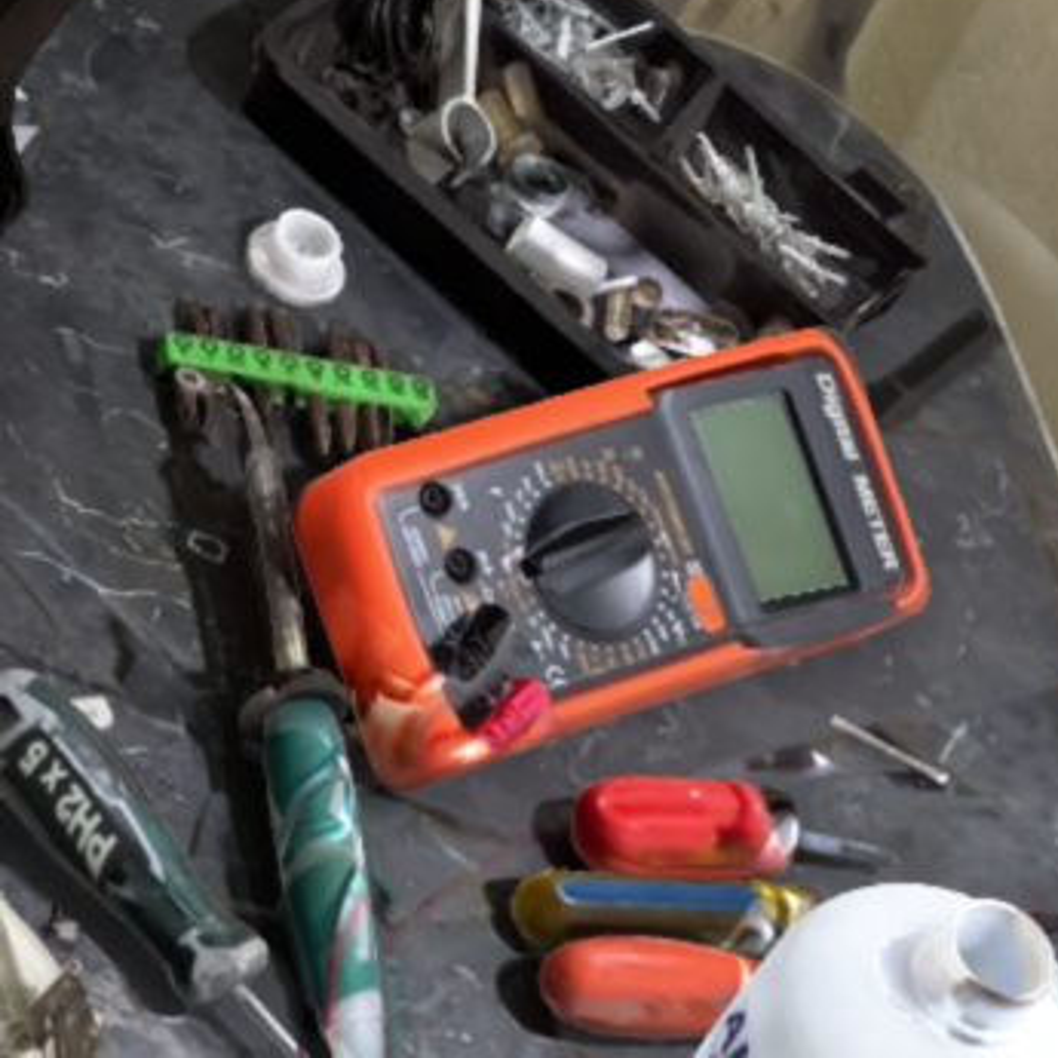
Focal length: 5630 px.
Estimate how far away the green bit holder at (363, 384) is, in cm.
167.3
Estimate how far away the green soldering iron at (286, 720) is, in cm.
155.5
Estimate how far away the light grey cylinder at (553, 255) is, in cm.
172.5
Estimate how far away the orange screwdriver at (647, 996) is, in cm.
150.9
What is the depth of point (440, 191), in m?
1.726
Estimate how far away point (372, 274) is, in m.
1.693
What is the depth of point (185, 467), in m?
1.604
